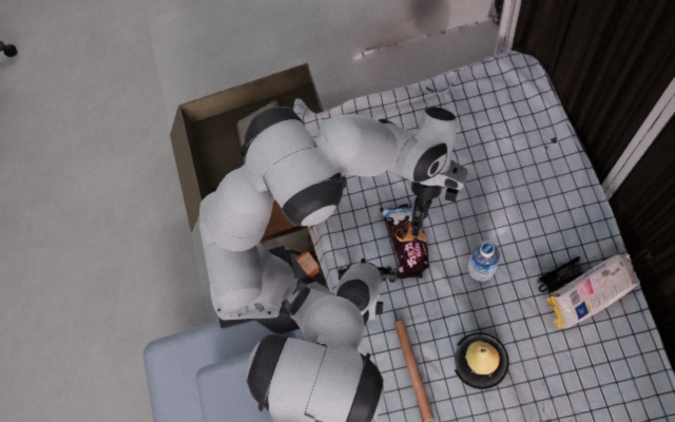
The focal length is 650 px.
[request] Work out how far the brown wooden stick at pixel (x=406, y=344) is from the camera's viewpoint.
[reply] The brown wooden stick at pixel (x=406, y=344) sits about 5 feet away.
[request] Along the viewing direction, how far away is the carton at pixel (x=191, y=195)?
[reply] Depth: 7 feet.
[request] What's the distance to the clear plastic bottle at pixel (x=478, y=267) from the camera position?
[reply] About 5 feet from the camera.
[request] Depth reading at the yellow pear at pixel (x=484, y=363)?
[reply] That's 5 feet.
[request] distance from camera to the surface at (x=266, y=275)?
[reply] Its depth is about 5 feet.
